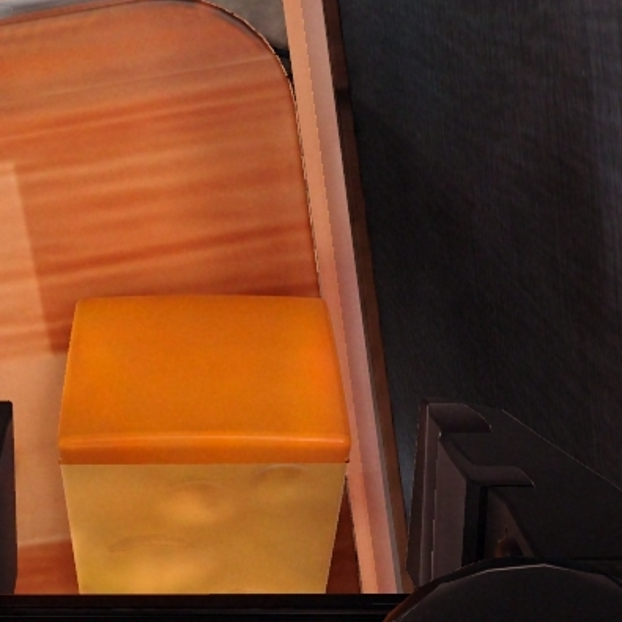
I need the distance between the fingertips and the spot at pixel column 581, row 257. I need it in cm.
Answer: 14.6
How far is the spot at pixel column 592, row 326 from where the fingertips are in cm?
Answer: 14.5
